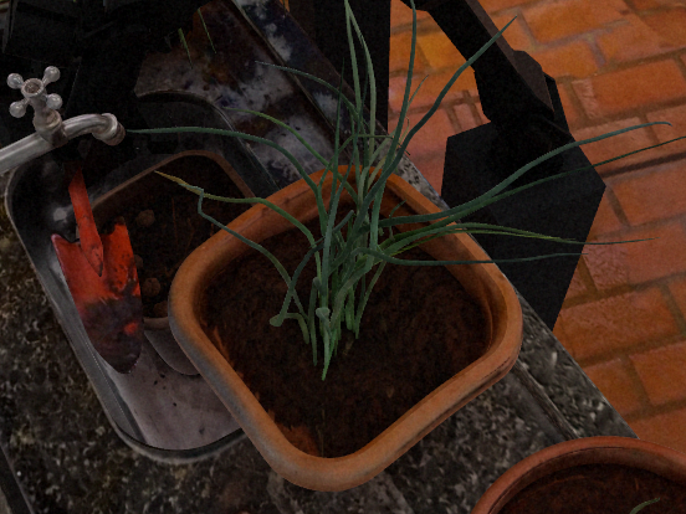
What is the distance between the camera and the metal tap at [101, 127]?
The depth at the metal tap at [101, 127] is 854mm.
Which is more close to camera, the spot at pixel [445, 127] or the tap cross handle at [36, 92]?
Checking the spot at pixel [445, 127] against the tap cross handle at [36, 92], the one with less depth is the tap cross handle at [36, 92].
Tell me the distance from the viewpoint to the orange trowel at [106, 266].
The orange trowel at [106, 266] is at a depth of 1025mm.
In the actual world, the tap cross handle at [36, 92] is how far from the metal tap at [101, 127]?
The tap cross handle at [36, 92] and the metal tap at [101, 127] are 81mm apart.
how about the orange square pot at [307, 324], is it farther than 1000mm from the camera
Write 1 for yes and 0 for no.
0
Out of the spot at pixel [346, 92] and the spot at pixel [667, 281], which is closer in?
Depth-wise, of the spot at pixel [346, 92] and the spot at pixel [667, 281], the nearer is the spot at pixel [346, 92].
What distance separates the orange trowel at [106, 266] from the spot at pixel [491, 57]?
From the orange trowel at [106, 266] to the spot at pixel [491, 57] it is 451mm.
